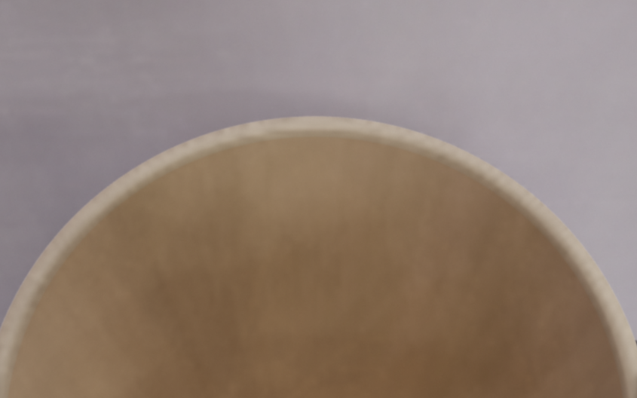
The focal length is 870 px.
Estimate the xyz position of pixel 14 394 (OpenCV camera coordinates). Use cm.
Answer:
(-4.1, 2.7, 11.7)

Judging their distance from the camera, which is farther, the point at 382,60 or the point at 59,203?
the point at 59,203

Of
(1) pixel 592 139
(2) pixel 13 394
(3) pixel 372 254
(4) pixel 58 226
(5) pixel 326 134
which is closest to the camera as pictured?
(2) pixel 13 394

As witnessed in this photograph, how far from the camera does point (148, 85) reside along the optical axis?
0.186 metres

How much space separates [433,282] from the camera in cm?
15.9

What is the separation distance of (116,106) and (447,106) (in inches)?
2.91

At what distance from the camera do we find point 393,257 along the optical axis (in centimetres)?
16.0

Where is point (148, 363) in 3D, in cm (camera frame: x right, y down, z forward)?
(-3.2, 3.1, 16.2)

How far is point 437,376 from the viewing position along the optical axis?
0.589 ft

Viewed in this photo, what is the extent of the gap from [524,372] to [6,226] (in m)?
0.149

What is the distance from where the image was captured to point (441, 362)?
175mm

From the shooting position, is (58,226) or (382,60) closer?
(382,60)

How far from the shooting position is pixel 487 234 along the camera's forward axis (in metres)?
0.140

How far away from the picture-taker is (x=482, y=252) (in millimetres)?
144

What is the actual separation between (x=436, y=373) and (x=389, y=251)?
3.5 centimetres

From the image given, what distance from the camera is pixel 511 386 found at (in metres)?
0.154

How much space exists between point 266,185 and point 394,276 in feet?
0.110

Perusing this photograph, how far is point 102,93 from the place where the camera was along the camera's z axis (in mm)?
187

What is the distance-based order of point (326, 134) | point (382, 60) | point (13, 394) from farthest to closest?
point (382, 60)
point (326, 134)
point (13, 394)

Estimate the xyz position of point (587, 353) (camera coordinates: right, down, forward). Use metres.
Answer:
(0.039, 0.022, 0.126)

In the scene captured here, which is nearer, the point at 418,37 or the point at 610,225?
the point at 418,37

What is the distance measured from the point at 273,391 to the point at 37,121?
0.273ft

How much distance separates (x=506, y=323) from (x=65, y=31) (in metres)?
0.101
